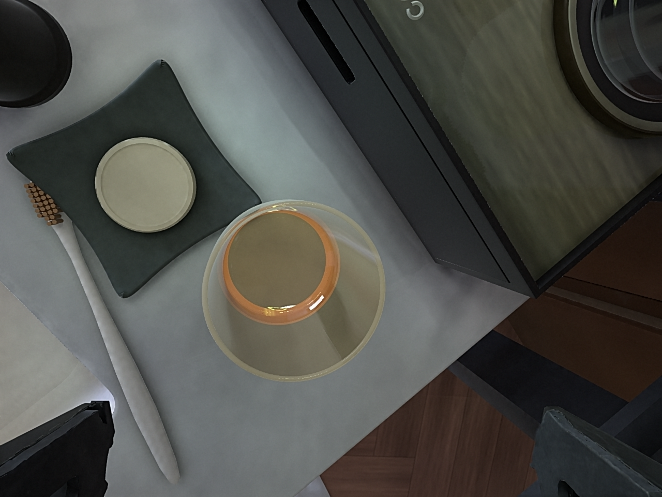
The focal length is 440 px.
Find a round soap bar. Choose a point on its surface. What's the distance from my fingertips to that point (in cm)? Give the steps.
Where the fingertips would meet: at (320, 429), depth ≈ 9.3 cm
Round soap bar: at (131, 173), depth ≈ 20.8 cm
Forward = object depth − fingertip depth = 20.8 − 9.3 = 11.5 cm
Right of the fingertips ≈ -9.2 cm
Down from the fingertips ≈ -7.3 cm
Total distance = √(forward² + right² + down²) = √(11.5² + (-9.2)² + (-7.3)²) = 16.4 cm
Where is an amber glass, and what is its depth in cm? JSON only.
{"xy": [262, 311], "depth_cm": 23.7}
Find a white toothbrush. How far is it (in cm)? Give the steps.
Pixel: (148, 416)
Edge pixels: (40, 189), (179, 478)
Apparent span = √((179 − 40)² + (478 − 189)²) = 321 px
Physical span ≈ 16.9 cm
Distance = focal length × physical span ÷ apparent span = 440 × 16.9 ÷ 321 = 23.2 cm
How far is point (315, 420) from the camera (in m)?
0.27
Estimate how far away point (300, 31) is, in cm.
21.0
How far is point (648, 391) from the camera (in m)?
0.31
